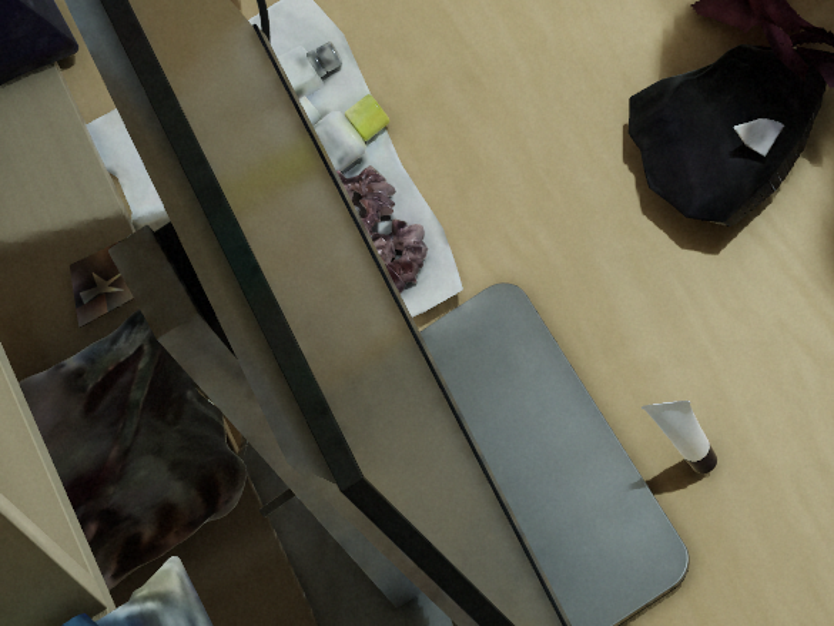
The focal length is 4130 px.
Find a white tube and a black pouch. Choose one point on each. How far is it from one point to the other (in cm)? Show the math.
White tube: pixel (677, 427), depth ≈ 241.3 cm
Black pouch: pixel (754, 130), depth ≈ 251.0 cm
Gap across the image ≈ 18.2 cm
Depth gap = 251.0 - 241.3 = 9.7 cm
Straight-line distance = √(gap across the image² + depth gap²) = √(18.2² + 9.7²) = 20.6 cm
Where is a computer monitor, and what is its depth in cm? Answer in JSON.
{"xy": [556, 528], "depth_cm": 246.9}
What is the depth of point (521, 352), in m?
2.536
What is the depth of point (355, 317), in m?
2.198
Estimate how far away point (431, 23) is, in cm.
268.4
